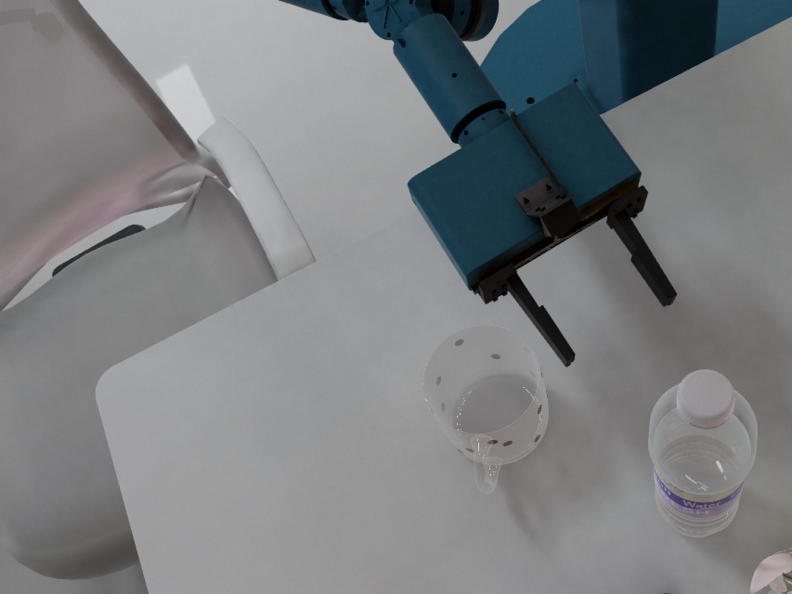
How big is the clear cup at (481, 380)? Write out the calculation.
Actual span ≈ 11.4 cm
Edges: (452, 334), (528, 454)
Apparent span = √((528 - 452)² + (454 - 334)²) = 142 px
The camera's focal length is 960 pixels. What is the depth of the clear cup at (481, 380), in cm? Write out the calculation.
Distance from the camera = focal length · actual span / apparent span = 960 · 11.4 / 142 = 77.1 cm
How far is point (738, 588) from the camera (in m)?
0.693
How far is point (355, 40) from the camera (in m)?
2.047
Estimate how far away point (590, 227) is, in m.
0.857
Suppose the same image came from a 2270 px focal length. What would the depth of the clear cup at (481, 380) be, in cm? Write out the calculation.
Distance from the camera = focal length · actual span / apparent span = 2270 · 11.4 / 142 = 182.2 cm
